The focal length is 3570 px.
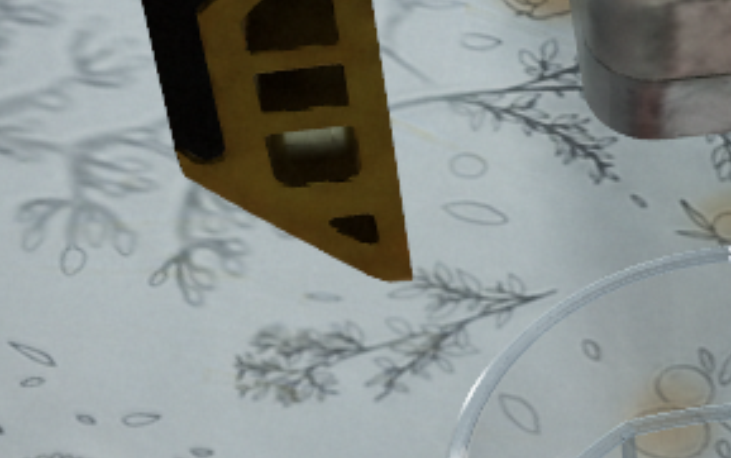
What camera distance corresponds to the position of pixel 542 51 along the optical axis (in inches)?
25.37

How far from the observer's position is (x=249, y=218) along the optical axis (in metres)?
0.622

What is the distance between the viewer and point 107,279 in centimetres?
61.4

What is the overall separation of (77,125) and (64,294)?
0.040 meters

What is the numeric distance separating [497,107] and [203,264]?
6.2cm

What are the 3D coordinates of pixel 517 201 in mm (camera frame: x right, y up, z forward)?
(26, 5, 620)

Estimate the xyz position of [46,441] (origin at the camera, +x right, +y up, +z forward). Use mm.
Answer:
(-52, -35, 591)

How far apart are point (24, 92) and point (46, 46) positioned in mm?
12

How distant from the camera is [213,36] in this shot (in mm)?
405

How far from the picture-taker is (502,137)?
631 mm

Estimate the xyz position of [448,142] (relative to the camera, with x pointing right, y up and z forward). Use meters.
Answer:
(0.015, 0.015, 0.631)

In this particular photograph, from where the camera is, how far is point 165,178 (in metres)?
0.630

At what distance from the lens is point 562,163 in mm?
626

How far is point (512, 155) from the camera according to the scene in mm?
628

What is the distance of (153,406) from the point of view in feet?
1.952
